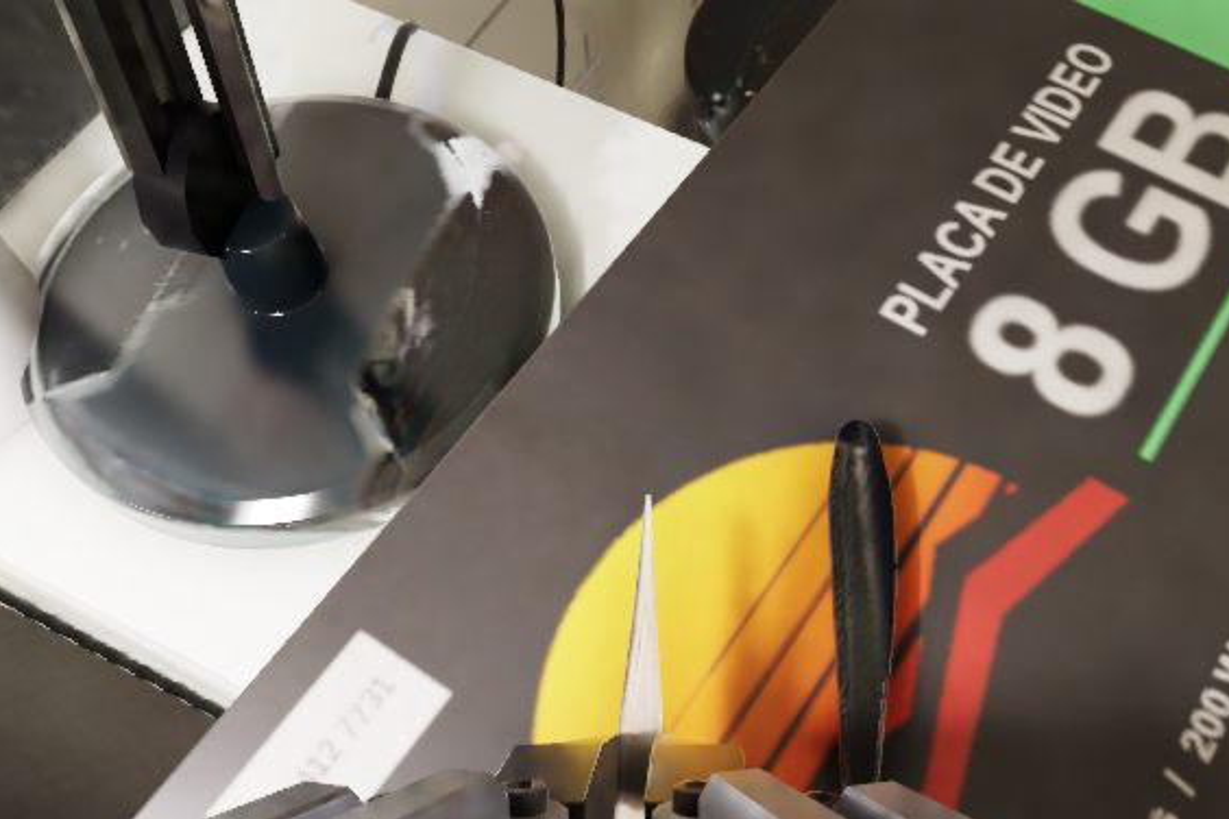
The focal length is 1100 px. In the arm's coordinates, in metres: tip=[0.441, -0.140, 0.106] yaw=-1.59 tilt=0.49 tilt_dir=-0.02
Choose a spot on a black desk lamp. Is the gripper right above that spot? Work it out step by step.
Black desk lamp: pixel (356, 308)
Going straight down, the gripper lands at: (644, 769)
Error right in the picture ≈ -0.088 m
Error up in the picture ≈ 0.145 m
Picture right, in the arm's axes = (cos(yaw), sin(yaw)) = (cos(-1.59), sin(-1.59)) = (-0.019, -1.000)
Picture up, in the arm's axes = (-sin(yaw), cos(yaw)) = (1.000, -0.019)
Move = error right × picture right + error up × picture up = -0.088 × (-0.019, -1.000) + 0.145 × (1.000, -0.019) = (0.147, 0.085) m
New position = tip + move = (0.441, -0.140) + (0.147, 0.085) = (0.588, -0.055) m
Distance to move = √(0.147² + 0.085²) = 0.170 m
Lined up (within 0.02 m)? 0.170 ≥ 0.02, so no
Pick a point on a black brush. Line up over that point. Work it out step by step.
Black brush: pixel (872, 512)
Going straight down, the gripper lands at: (644, 769)
Error right in the picture ≈ 0.045 m
Error up in the picture ≈ 0.049 m
Picture right, in the arm's axes = (cos(yaw), sin(yaw)) = (cos(-1.59), sin(-1.59)) = (-0.019, -1.000)
Picture up, in the arm's axes = (-sin(yaw), cos(yaw)) = (1.000, -0.019)
Move = error right × picture right + error up × picture up = 0.045 × (-0.019, -1.000) + 0.049 × (1.000, -0.019) = (0.048, -0.046) m
New position = tip + move = (0.441, -0.140) + (0.048, -0.046) = (0.489, -0.186) m
Distance to move = √(0.048² + (-0.046)²) = 0.066 m
Lined up already (within 0.02 m)? 0.066 ≥ 0.02, so no
